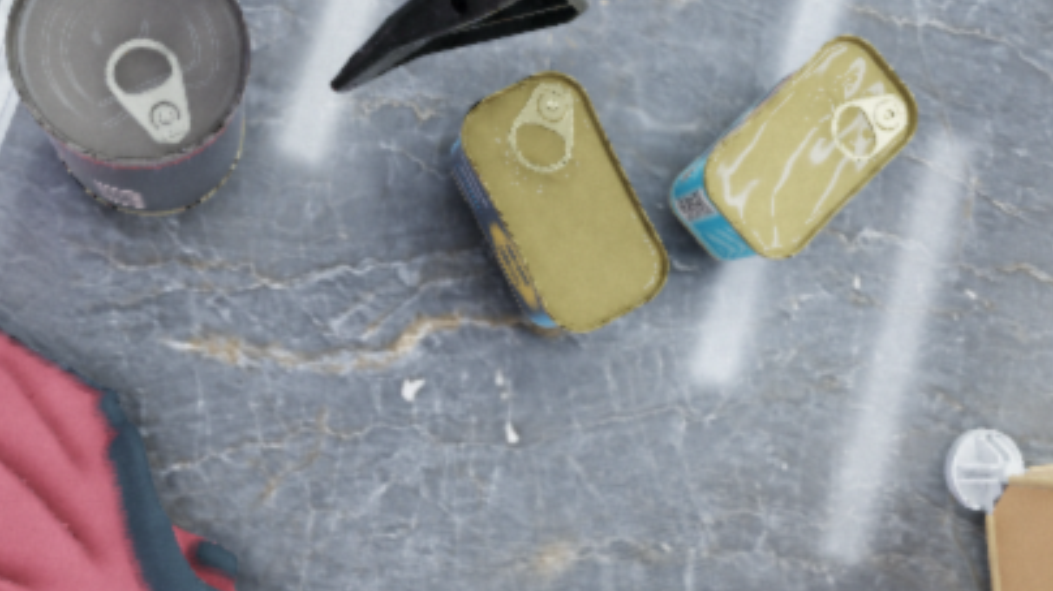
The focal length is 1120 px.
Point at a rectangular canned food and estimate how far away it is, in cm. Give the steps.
Location: (827, 100)
Edge pixels: (704, 249), (888, 65)
Apparent span = √((888 − 704)² + (249 − 65)²) = 260 px
Physical span ≈ 10.7 cm
Distance = focal length × physical span / apparent span = 1120 × 10.7 / 260 = 46.1 cm
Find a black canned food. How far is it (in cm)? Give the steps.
Location: (162, 82)
Edge pixels: (11, 74), (250, 74)
Apparent span = 250 − 11 = 239 px
Physical span ≈ 7.3 cm
Distance = focal length × physical span / apparent span = 1120 × 7.3 / 239 = 34.2 cm
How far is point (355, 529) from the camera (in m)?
0.461
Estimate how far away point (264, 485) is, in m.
0.454
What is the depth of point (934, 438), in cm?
52.2
